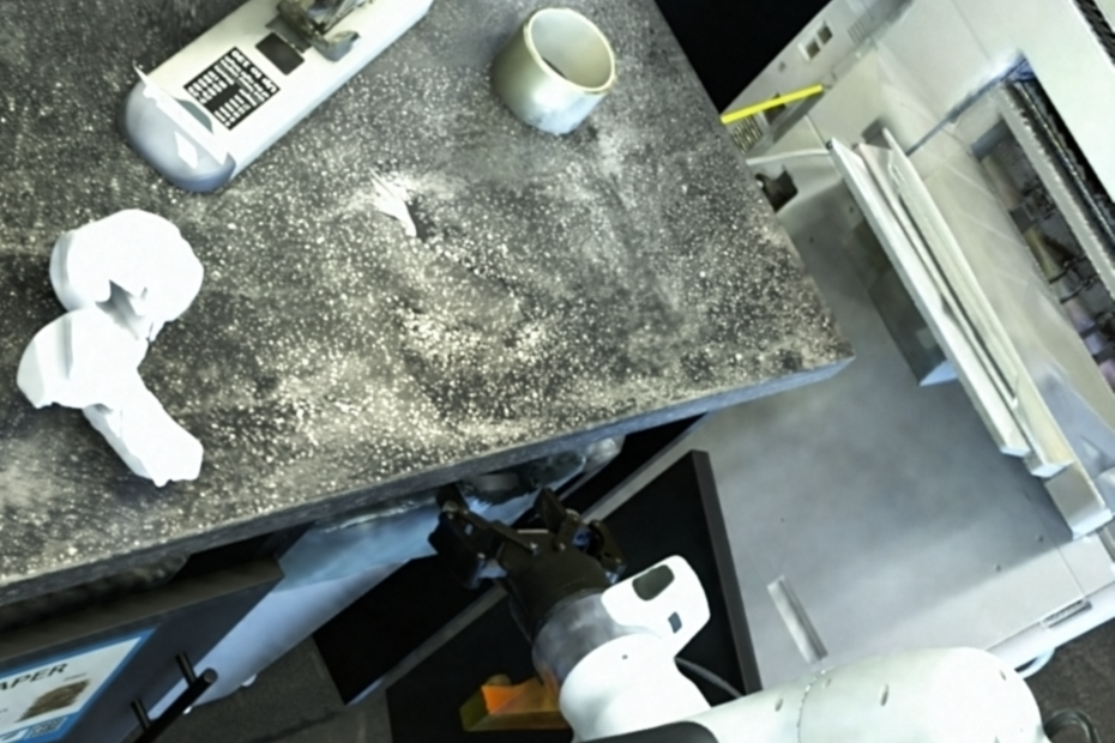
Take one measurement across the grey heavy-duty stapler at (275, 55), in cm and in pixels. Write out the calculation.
Physical size ≈ 8.2 cm
Edges: (236, 10), (317, 105)
Size in the image = √((317 − 236)² + (105 − 10)²) = 125 px
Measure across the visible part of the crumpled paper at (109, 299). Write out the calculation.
Physical size ≈ 12.9 cm
Edges: (109, 215), (109, 444)
Size in the image = 444 − 215 = 229 px
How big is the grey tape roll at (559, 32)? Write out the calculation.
Physical size ≈ 9.5 cm
Edges: (514, 113), (593, 25)
Size in the image = √((593 − 514)² + (113 − 25)²) = 118 px
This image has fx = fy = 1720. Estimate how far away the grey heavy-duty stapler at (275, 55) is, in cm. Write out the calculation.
Distance = focal length × physical size ÷ size in the image = 1720 × 8.2 ÷ 125 = 112.8 cm
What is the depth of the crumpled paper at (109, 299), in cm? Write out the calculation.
Distance = focal length × physical size ÷ size in the image = 1720 × 12.9 ÷ 229 = 96.9 cm
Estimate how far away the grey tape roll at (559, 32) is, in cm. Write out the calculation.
Distance = focal length × physical size ÷ size in the image = 1720 × 9.5 ÷ 118 = 138.5 cm
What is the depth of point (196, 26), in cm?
116.9
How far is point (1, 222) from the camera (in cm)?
101.8
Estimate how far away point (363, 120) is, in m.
1.22
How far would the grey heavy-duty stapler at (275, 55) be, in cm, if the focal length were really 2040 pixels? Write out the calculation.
Distance = focal length × physical size ÷ size in the image = 2040 × 8.2 ÷ 125 = 133.8 cm
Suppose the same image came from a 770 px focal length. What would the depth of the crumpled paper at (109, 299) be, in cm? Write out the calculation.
Distance = focal length × physical size ÷ size in the image = 770 × 12.9 ÷ 229 = 43.4 cm
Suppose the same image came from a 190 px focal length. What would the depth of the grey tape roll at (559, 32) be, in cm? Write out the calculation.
Distance = focal length × physical size ÷ size in the image = 190 × 9.5 ÷ 118 = 15.3 cm
